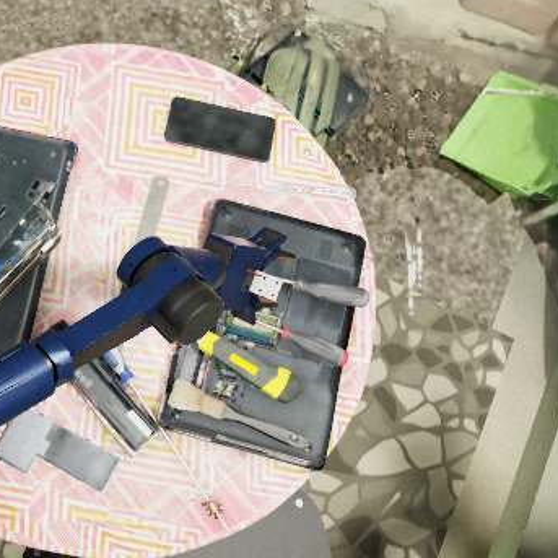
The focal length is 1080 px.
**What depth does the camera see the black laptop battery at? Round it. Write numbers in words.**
One hundred forty-six centimetres.

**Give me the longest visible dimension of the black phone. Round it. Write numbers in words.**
Sixteen centimetres.

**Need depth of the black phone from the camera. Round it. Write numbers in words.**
One hundred sixty-one centimetres.

